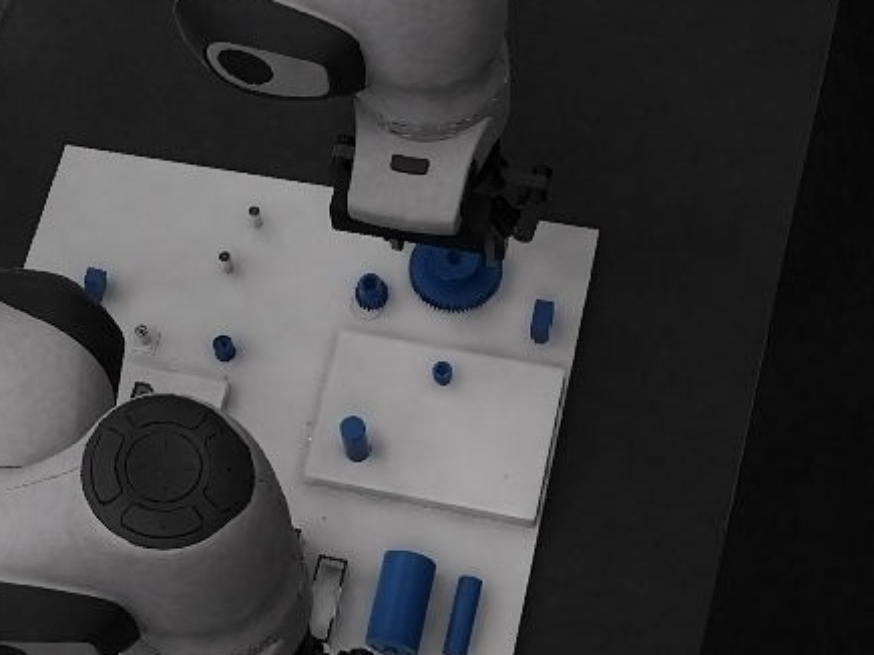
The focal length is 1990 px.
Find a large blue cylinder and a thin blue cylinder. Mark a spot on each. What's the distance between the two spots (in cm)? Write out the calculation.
Large blue cylinder: at (392, 617), depth ≈ 120.0 cm
Thin blue cylinder: at (465, 599), depth ≈ 121.7 cm
Difference in the image plane ≈ 4.6 cm
Depth difference = 121.7 - 120.0 = 1.7 cm
Straight-line distance = √(difference in the image plane² + depth difference²) = √(4.6² + 1.7²) = 4.9 cm
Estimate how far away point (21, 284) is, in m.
0.906
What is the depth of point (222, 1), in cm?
105.3
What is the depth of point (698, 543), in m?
1.236
